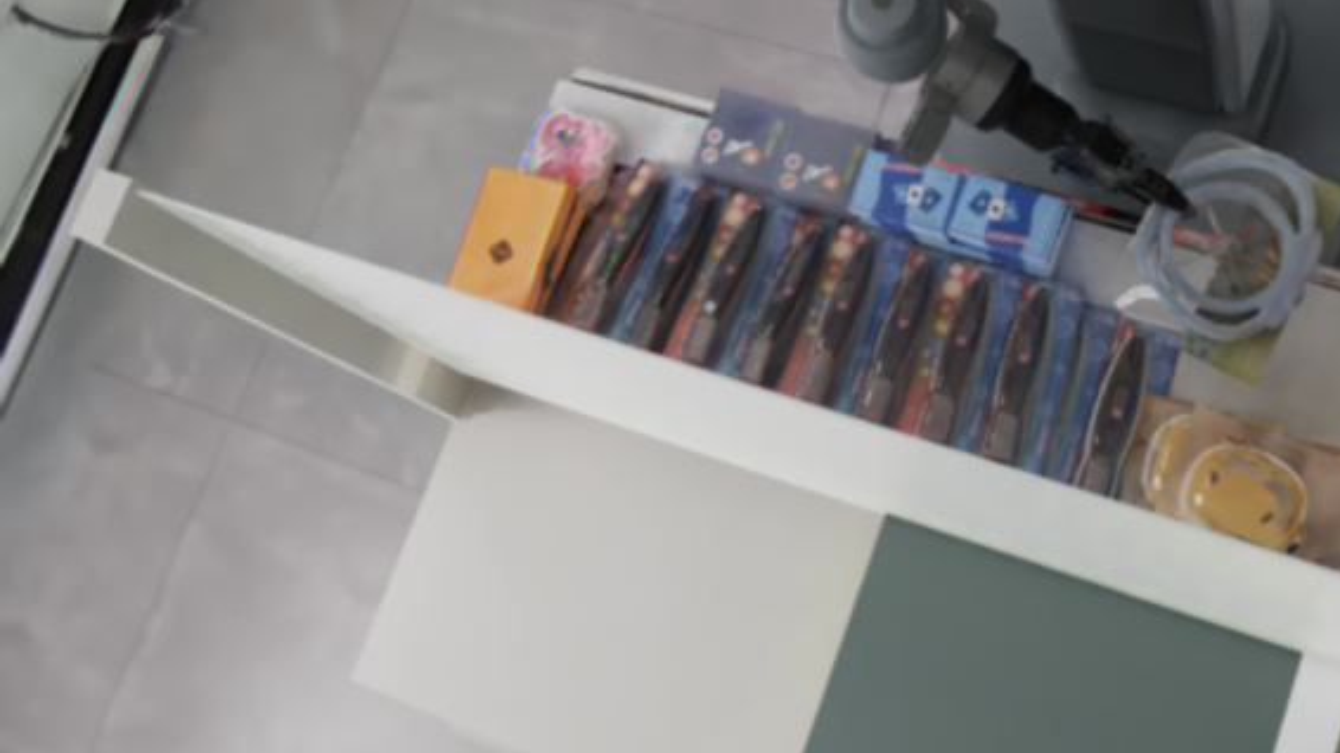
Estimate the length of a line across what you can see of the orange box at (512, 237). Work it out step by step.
Real size ≈ 9.1 cm
Endpoints: (469, 222), (558, 253)
Apparent size = √((558 - 469)² + (253 - 222)²) = 94 px
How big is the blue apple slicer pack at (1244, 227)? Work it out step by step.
Real size ≈ 18.2 cm
Endpoints: (1183, 350), (1280, 155)
Apparent size = √((1280 - 1183)² + (350 - 155)²) = 218 px
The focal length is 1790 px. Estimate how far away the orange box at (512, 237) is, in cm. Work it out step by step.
Depth = focal length × real size / apparent size = 1790 × 9.1 / 94 = 173.3 cm
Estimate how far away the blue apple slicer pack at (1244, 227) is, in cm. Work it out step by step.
Depth = focal length × real size / apparent size = 1790 × 18.2 / 218 = 149.4 cm
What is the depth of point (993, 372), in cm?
158.7
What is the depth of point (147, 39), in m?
2.887
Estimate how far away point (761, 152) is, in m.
1.672
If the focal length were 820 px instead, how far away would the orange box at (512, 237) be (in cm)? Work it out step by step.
Depth = focal length × real size / apparent size = 820 × 9.1 / 94 = 79.4 cm
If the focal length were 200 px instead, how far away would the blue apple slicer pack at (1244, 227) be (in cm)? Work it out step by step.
Depth = focal length × real size / apparent size = 200 × 18.2 / 218 = 16.7 cm
